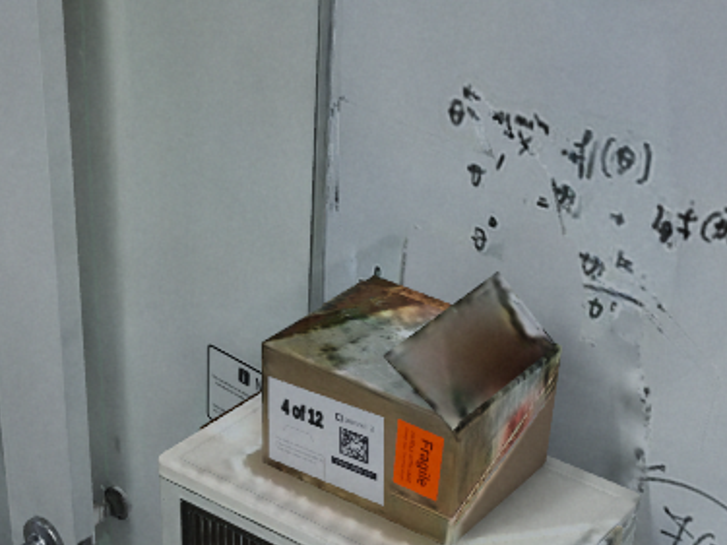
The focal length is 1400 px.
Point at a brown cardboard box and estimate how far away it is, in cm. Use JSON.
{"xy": [454, 423], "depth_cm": 138.7}
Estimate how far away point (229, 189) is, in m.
1.94
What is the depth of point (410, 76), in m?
1.64
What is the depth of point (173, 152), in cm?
198.3
